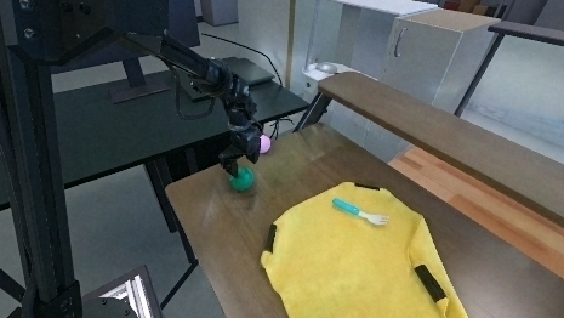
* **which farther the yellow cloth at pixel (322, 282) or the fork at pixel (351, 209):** fork
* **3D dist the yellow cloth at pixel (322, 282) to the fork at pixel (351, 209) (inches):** 5.7
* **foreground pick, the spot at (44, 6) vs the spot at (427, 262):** spot at (44, 6)
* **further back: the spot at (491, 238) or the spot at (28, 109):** spot at (491, 238)
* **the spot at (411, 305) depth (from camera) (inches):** 15.5
